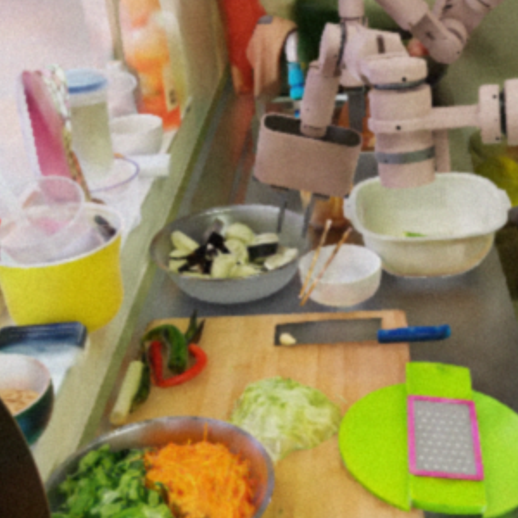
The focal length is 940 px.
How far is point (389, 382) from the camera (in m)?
1.268
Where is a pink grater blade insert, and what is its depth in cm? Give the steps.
Position in the image: (456, 437)
Opposite edges: (407, 439), (479, 437)
Span in the image = √((479 − 407)² + (439 − 437)²) = 72 px
Actual span ≈ 9.0 cm
Depth = focal length × actual span / span in the image = 940 × 9.0 / 72 = 117.5 cm
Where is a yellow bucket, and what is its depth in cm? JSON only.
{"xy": [35, 237], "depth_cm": 113.0}
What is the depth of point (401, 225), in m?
1.673
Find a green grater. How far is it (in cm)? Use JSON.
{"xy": [382, 434], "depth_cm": 115.0}
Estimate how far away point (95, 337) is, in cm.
123.1
